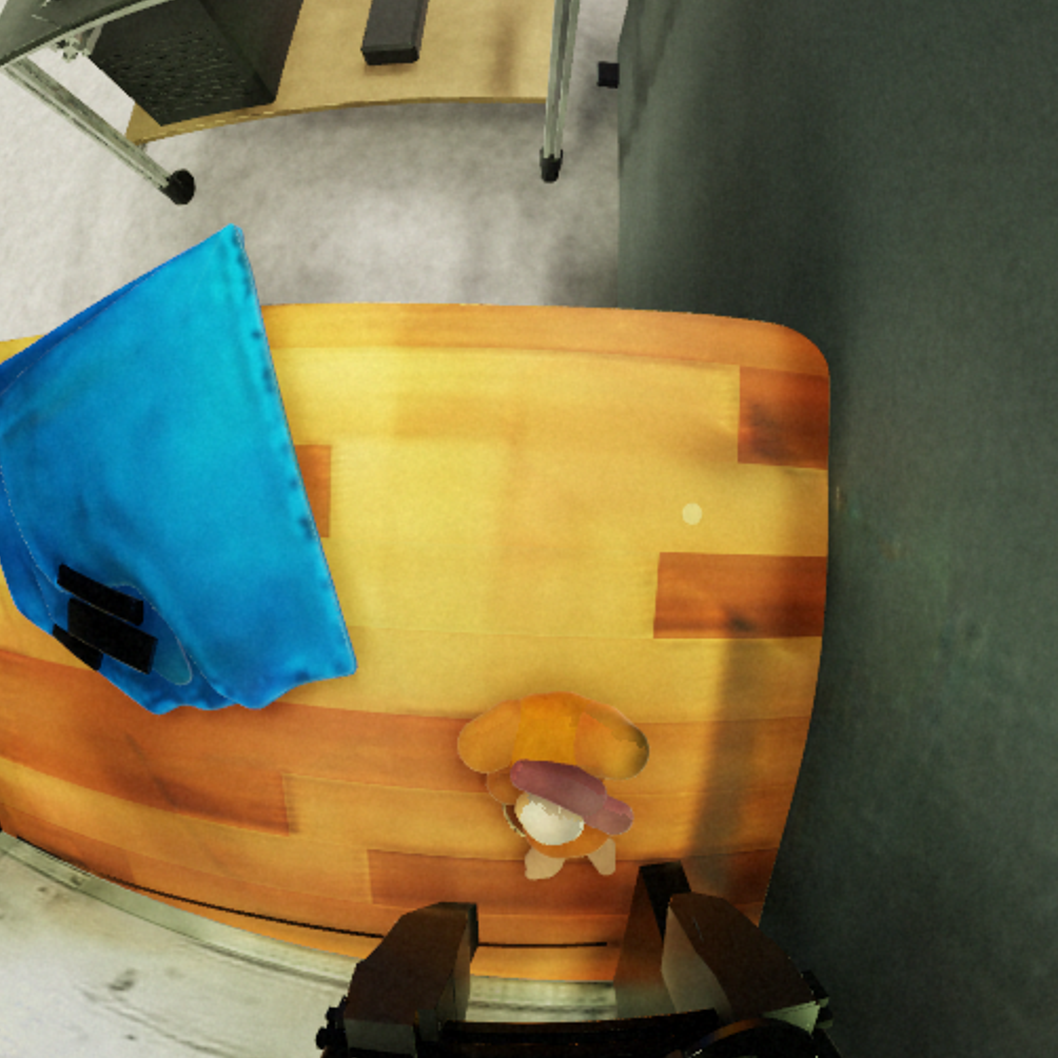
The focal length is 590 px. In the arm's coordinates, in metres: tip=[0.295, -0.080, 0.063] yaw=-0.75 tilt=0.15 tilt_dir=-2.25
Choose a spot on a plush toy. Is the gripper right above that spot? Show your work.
Plush toy: pixel (572, 816)
Spot straight below the gripper: (558, 842)
Error right in the image ≈ 0.003 m
Error up in the image ≈ 0.016 m
Image right, in the arm's axes = (cos(yaw), sin(yaw)) = (cos(-0.75), sin(-0.75)) = (0.732, -0.682)
Image up, in the arm's axes = (-sin(yaw), cos(yaw)) = (0.682, 0.732)
Move = error right · image right + error up · image up = 0.003 · (0.732, -0.682) + 0.016 · (0.682, 0.732) = (0.013, 0.010) m
Goal = tip + move = (0.295, -0.080) + (0.013, 0.010) = (0.308, -0.070) m
Distance to move = √(0.013² + 0.010²) = 0.016 m
Lined up (within 0.02 m)? 0.016 < 0.02, so yes
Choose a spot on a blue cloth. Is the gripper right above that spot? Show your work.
Blue cloth: pixel (178, 487)
Spot straight below the gripper: (558, 842)
Error right in the image ≈ -0.125 m
Error up in the image ≈ 0.112 m
Image right, in the arm's axes = (cos(yaw), sin(yaw)) = (cos(-0.75), sin(-0.75)) = (0.732, -0.682)
Image up, in the arm's axes = (-sin(yaw), cos(yaw)) = (0.682, 0.732)
Move = error right · image right + error up · image up = -0.125 · (0.732, -0.682) + 0.112 · (0.682, 0.732) = (-0.015, 0.167) m
Goal = tip + move = (0.295, -0.080) + (-0.015, 0.167) = (0.280, 0.087) m
Distance to move = √((-0.015)² + 0.167²) = 0.168 m
Lined up (within 0.02 m)? 0.168 ≥ 0.02, so no
